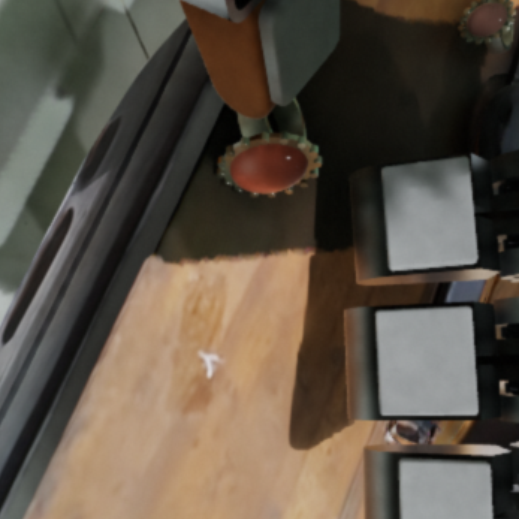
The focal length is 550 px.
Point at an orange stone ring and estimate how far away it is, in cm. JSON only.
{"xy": [255, 157], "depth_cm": 12.7}
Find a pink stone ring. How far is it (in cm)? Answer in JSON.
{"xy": [495, 5], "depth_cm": 17.8}
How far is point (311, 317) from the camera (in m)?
0.164
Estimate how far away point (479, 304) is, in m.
0.137
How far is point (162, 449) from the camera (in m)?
0.140
